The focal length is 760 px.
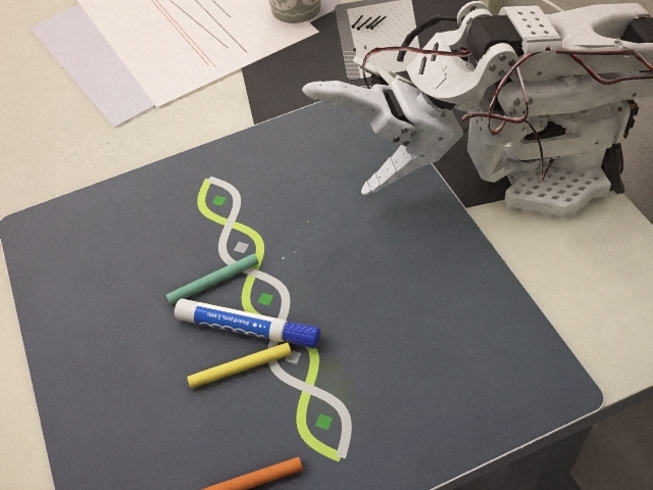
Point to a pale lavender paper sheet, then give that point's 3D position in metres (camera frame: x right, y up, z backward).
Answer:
(109,70), at (-0.232, 0.186, -0.816)

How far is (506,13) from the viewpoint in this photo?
558mm

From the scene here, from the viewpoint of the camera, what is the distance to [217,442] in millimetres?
552

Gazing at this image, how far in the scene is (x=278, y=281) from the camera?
63.2 centimetres

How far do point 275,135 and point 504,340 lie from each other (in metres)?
0.300

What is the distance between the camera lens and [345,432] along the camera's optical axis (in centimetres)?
54.8

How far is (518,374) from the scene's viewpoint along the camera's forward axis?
565 mm

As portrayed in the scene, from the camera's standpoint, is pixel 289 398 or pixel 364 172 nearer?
pixel 289 398

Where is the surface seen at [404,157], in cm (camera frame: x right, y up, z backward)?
(6.4, 7.2, -62.5)

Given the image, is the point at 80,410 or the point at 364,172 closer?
the point at 80,410

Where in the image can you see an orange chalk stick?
(258, 476)

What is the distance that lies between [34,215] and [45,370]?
0.166m

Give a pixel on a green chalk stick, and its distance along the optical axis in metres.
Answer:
[196, 289], 0.626 metres

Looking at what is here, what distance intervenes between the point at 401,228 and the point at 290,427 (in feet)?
0.657

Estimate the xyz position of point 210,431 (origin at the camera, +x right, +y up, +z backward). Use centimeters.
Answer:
(-8.5, -13.6, -55.8)

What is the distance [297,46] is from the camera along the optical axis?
2.677 ft

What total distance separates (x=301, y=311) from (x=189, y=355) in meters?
0.095

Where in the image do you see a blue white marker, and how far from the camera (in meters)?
(196,314), 0.601 meters

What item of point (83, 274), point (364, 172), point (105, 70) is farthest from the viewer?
point (105, 70)

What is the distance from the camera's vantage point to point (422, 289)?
616 millimetres

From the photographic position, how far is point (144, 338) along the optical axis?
0.610 meters

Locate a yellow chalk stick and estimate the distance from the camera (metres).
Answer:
(215,375), 0.576 metres
